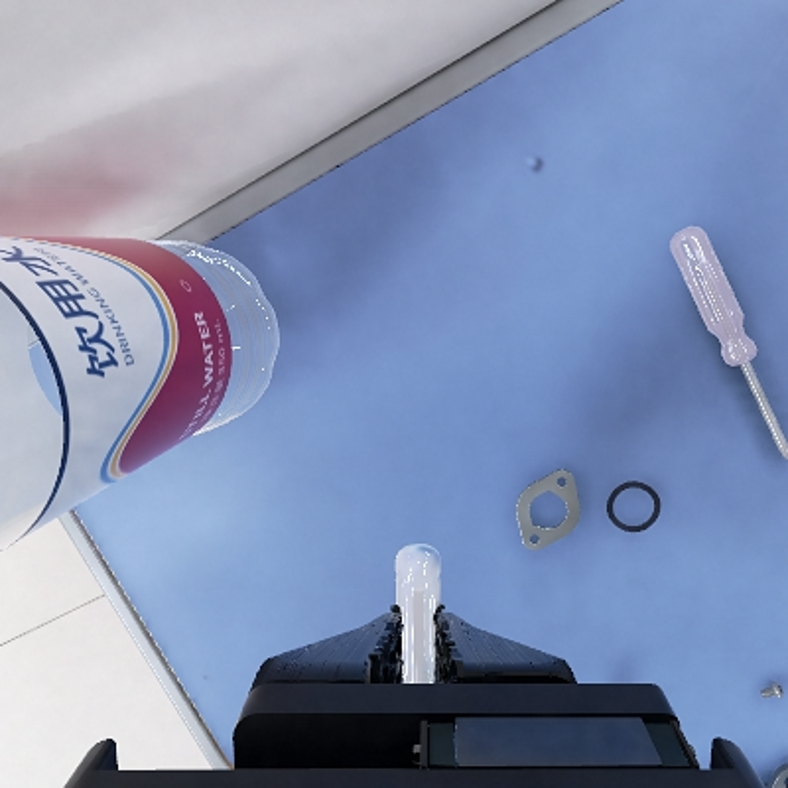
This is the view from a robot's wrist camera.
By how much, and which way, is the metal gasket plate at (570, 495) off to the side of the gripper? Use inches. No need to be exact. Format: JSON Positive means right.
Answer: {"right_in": 2}
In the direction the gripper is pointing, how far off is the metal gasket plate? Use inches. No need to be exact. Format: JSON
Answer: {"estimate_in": 2}
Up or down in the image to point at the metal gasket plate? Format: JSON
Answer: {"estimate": "up"}
